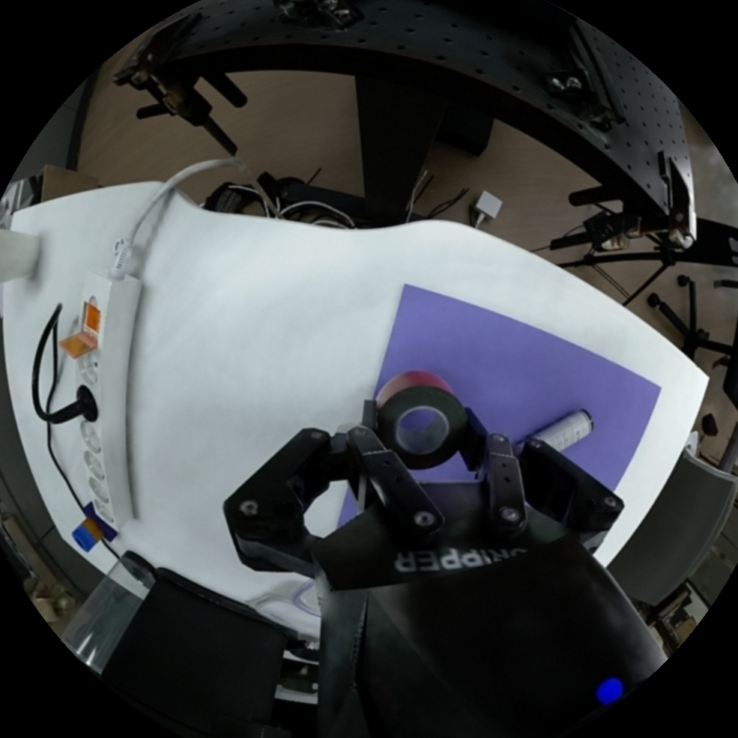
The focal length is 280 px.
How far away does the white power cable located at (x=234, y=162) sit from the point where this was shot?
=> 21.2 cm
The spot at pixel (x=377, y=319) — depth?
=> 19.6 cm
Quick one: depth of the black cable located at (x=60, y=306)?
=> 14.4 cm
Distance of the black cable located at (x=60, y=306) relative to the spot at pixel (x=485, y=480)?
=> 34.9 cm
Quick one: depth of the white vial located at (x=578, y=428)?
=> 18.9 cm
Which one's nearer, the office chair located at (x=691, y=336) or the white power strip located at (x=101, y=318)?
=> the white power strip
